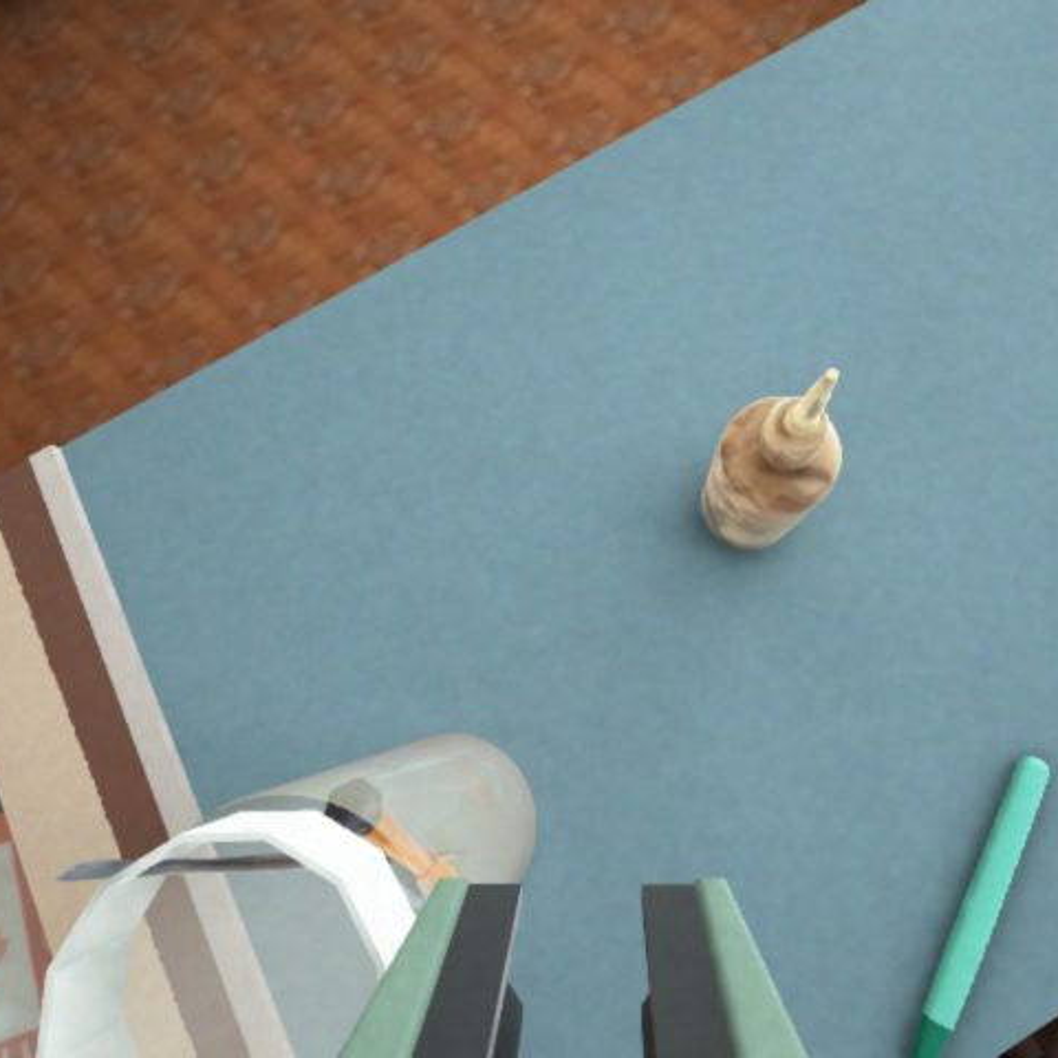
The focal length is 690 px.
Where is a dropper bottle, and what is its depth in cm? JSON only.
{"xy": [730, 505], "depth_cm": 23.0}
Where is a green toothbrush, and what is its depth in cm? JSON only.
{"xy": [1021, 805], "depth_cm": 25.1}
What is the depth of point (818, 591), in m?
0.28
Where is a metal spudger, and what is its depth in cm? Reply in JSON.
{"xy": [241, 862], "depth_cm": 14.7}
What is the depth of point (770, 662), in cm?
27.3
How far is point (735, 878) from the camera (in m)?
0.26
